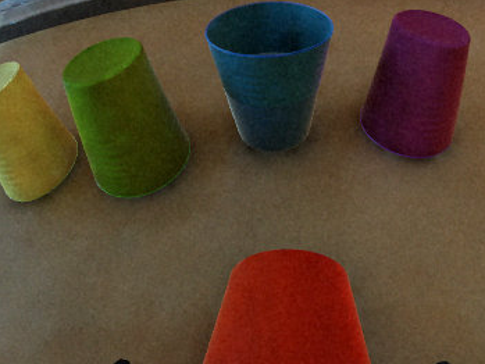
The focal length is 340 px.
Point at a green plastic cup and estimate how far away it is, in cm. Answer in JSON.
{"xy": [128, 142], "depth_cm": 18.4}
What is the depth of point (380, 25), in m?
0.374
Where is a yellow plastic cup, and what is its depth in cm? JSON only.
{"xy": [28, 172], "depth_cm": 19.3}
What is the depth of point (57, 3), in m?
0.415
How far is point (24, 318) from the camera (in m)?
0.145
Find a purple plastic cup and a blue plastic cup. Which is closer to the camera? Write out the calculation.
Purple plastic cup: pixel (423, 39), depth ≈ 18.0 cm
Blue plastic cup: pixel (293, 40), depth ≈ 23.3 cm
Depths: 18.0 < 23.3
Closer: purple plastic cup
